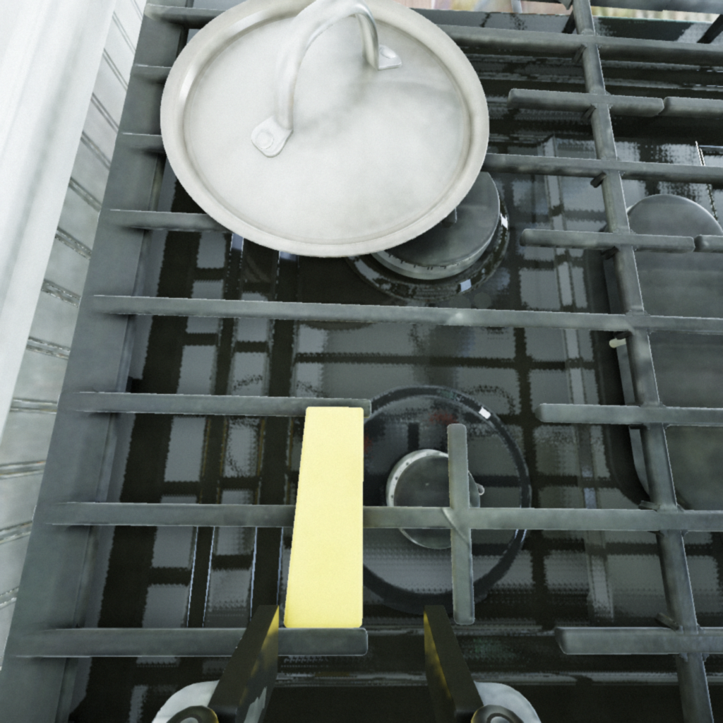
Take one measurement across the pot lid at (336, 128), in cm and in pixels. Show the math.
Real span ~ 19.2 cm
Edges: (160, 128), (489, 128)
Span in pixels = 489 - 160 = 329 px
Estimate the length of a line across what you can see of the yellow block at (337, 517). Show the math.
Real span ~ 2.6 cm
Edges: (295, 517), (362, 517)
Span in pixels = 362 - 295 = 67 px
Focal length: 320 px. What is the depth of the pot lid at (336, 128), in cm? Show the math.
Depth = focal length * real span / span in pixels = 320 * 19.2 / 329 = 18.7 cm
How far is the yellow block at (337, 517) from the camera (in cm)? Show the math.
Depth = focal length * real span / span in pixels = 320 * 2.6 / 67 = 12.4 cm
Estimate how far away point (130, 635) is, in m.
0.137
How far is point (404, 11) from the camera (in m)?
0.210
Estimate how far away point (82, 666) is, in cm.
16.2
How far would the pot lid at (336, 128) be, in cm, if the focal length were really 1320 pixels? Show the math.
Depth = focal length * real span / span in pixels = 1320 * 19.2 / 329 = 77.0 cm
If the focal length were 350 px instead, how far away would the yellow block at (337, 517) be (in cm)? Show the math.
Depth = focal length * real span / span in pixels = 350 * 2.6 / 67 = 13.6 cm
